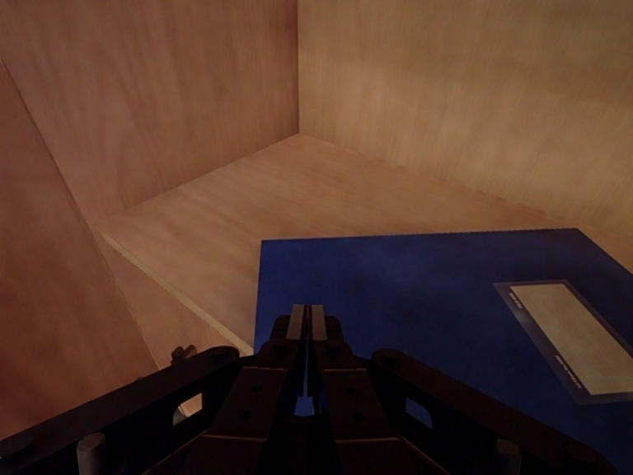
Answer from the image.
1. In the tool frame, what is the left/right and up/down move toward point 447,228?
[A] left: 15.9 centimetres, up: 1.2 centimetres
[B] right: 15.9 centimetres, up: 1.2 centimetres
B
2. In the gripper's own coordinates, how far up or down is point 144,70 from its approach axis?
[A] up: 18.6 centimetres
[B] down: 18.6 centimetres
A
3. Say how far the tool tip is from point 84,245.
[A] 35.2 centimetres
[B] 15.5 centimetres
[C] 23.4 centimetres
A
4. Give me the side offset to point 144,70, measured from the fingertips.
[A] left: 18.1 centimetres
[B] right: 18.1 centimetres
A
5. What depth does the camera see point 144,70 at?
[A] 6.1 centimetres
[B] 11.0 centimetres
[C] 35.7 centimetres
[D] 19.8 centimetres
C
